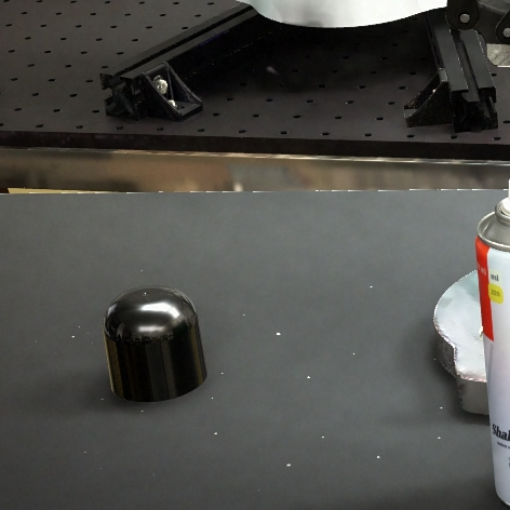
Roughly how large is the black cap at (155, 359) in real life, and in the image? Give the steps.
Physical size ≈ 6.4 cm
Edge pixels: (143, 285), (162, 400)
Apparent size = √((162 − 143)² + (400 − 285)²) = 117 px
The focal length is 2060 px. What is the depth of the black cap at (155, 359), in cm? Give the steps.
Depth = focal length × physical size / apparent size = 2060 × 6.4 / 117 = 112.7 cm
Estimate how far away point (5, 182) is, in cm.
145.7
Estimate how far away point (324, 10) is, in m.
1.45
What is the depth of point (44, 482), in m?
1.04
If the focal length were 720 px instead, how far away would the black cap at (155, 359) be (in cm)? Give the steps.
Depth = focal length × physical size / apparent size = 720 × 6.4 / 117 = 39.4 cm
